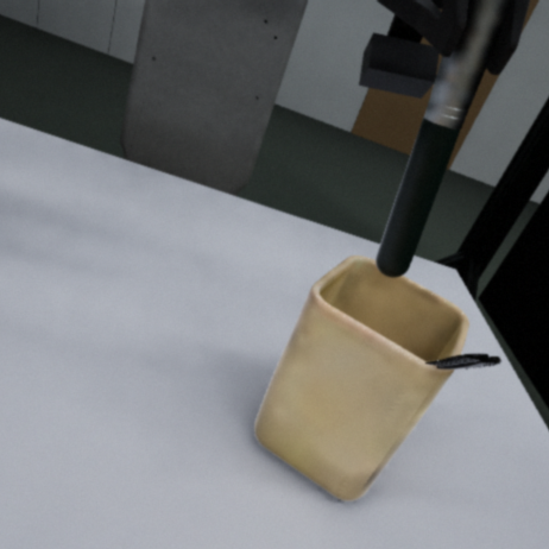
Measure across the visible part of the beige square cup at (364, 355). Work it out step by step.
Actual span ≈ 12.8 cm
Edges: (291, 466), (414, 281)
Span in pixels = √((414 − 291)² + (466 − 281)²) = 222 px
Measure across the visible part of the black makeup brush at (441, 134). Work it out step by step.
Actual span ≈ 1.6 cm
Edges: (420, 126), (456, 140)
Span in pixels = √((456 − 420)² + (140 − 126)²) = 39 px
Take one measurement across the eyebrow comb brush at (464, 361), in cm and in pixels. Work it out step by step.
Actual span ≈ 3.1 cm
Edges: (427, 364), (500, 359)
Span in pixels = √((500 − 427)² + (364 − 359)²) = 73 px
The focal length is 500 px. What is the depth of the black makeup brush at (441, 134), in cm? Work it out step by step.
Depth = focal length × actual span / span in pixels = 500 × 1.6 / 39 = 20.5 cm
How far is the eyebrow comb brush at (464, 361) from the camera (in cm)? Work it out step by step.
Depth = focal length × actual span / span in pixels = 500 × 3.1 / 73 = 21.2 cm
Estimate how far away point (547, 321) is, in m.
1.879
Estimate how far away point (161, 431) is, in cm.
28.1
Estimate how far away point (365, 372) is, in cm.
24.3
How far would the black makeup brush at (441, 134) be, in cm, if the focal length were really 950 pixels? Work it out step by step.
Depth = focal length × actual span / span in pixels = 950 × 1.6 / 39 = 39.0 cm
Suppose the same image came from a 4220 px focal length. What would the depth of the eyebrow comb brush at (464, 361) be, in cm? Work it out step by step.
Depth = focal length × actual span / span in pixels = 4220 × 3.1 / 73 = 179.2 cm
